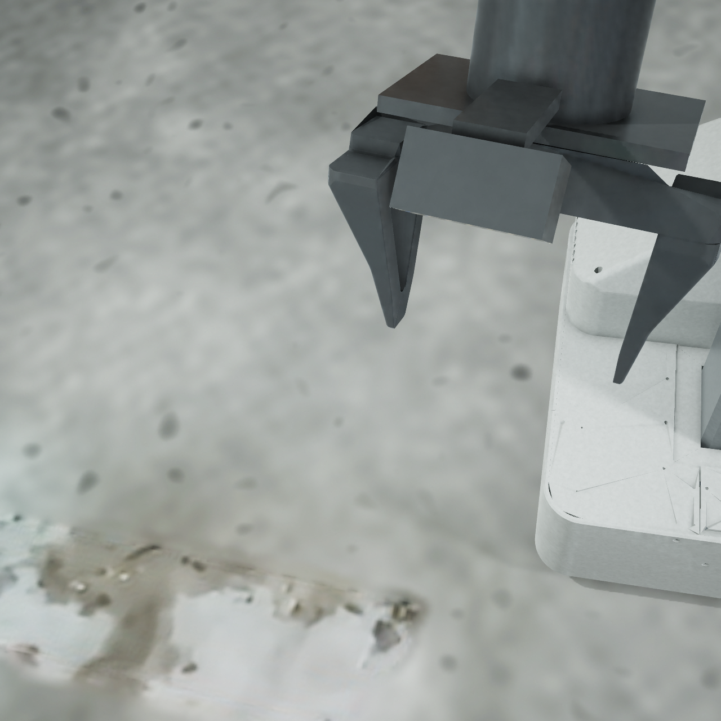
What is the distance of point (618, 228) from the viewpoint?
124.0 cm

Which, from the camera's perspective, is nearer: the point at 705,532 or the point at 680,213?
the point at 680,213

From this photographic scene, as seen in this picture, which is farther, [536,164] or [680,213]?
[680,213]

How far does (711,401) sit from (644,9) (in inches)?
37.58

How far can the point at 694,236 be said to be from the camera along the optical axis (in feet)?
1.008

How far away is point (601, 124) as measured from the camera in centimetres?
31.4

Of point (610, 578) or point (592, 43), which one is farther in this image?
point (610, 578)

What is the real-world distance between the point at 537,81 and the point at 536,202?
0.075 meters

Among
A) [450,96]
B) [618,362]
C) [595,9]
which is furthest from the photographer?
[618,362]

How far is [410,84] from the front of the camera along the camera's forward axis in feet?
1.106

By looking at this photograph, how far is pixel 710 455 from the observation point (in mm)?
1210

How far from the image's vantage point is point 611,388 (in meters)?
1.270

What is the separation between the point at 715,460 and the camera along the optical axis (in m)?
1.206

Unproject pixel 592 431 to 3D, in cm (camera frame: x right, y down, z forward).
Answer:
(29.7, 9.1, 124.0)

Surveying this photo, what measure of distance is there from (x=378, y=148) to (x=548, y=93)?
3.25 inches

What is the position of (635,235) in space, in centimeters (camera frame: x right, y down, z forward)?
(34.5, -15.8, 121.6)

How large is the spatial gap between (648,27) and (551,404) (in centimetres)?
99.1

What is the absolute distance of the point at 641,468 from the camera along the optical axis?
120.6cm

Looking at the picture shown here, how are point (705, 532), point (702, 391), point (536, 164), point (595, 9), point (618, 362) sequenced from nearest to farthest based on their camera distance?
1. point (536, 164)
2. point (595, 9)
3. point (618, 362)
4. point (705, 532)
5. point (702, 391)

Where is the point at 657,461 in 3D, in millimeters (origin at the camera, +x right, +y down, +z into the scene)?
(372, 126, 1210)

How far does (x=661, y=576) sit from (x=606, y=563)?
74mm

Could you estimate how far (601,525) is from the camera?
3.850 feet

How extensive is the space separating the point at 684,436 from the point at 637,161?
99.3cm
